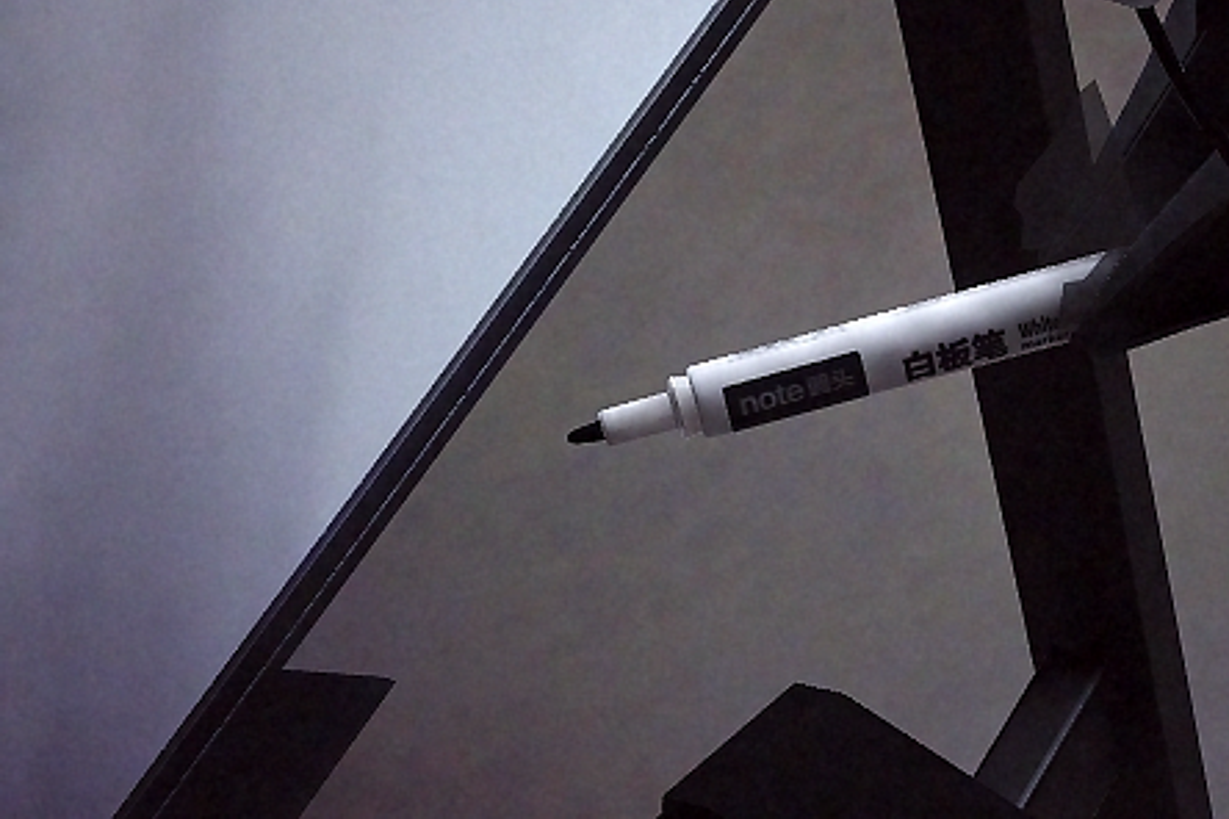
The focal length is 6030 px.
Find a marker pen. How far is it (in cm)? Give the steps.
Position in the image: (961, 330)
Opposite edges: (830, 327), (850, 400)
Apparent size = sqrt((850 - 830)**2 + (400 - 327)**2) = 76 px
Physical size ~ 1.5 cm
Distance from the camera = focal length * physical size / apparent size = 6030 * 1.5 / 76 = 119.0 cm
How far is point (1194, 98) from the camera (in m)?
1.132
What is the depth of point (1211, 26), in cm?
118.8
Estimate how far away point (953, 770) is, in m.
0.704
